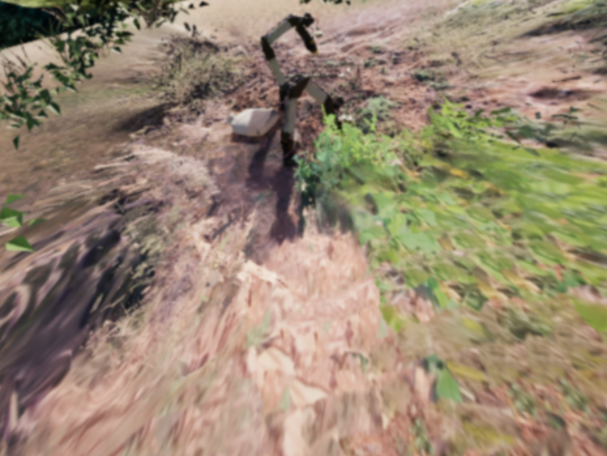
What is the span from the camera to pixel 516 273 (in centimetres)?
113.3

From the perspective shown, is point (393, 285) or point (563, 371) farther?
point (393, 285)

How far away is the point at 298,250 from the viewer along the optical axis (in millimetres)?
1369

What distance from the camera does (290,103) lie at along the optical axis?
5.400ft

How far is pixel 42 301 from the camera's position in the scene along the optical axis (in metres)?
1.173

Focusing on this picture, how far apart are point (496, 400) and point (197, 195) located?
1.632 meters

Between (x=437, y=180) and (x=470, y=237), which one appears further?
(x=437, y=180)

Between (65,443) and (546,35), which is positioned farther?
(546,35)

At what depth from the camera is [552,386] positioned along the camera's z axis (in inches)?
35.74

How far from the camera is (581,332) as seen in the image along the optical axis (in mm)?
982

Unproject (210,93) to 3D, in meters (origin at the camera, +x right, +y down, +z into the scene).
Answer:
(-0.869, -1.268, 2.878)

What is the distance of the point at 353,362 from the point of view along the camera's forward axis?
1046mm

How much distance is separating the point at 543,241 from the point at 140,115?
2.465 metres

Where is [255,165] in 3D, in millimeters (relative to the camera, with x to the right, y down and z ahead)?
(-297, -390, 1912)

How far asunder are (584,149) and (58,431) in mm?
2367

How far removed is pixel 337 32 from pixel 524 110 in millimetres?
2209

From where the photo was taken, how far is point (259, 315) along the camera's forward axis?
48.37 inches
